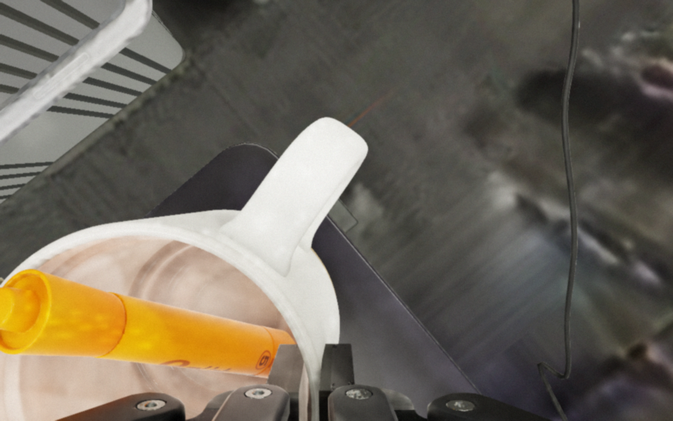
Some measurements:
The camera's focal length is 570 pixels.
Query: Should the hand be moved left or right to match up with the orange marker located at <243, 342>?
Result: left
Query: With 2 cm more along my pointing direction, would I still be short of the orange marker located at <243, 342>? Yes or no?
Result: yes
